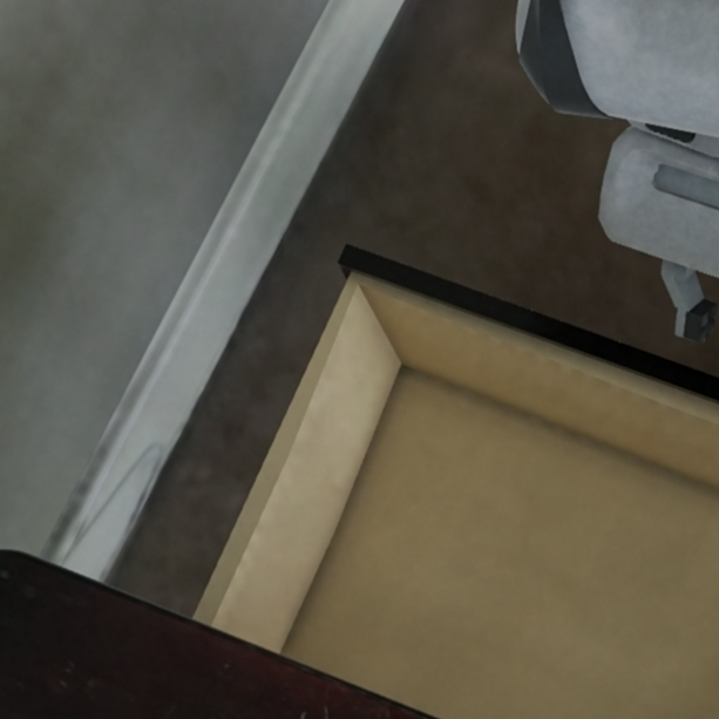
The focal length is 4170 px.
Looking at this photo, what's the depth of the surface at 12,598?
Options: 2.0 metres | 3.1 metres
2.0 metres
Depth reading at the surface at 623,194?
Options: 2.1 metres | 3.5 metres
2.1 metres
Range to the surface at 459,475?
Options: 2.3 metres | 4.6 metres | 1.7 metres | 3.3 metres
2.3 metres
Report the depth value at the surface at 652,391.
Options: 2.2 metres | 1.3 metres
2.2 metres
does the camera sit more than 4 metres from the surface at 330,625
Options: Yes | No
No
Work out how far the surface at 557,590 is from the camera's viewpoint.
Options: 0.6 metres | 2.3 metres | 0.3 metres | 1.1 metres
2.3 metres
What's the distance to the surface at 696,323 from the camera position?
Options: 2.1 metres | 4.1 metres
2.1 metres
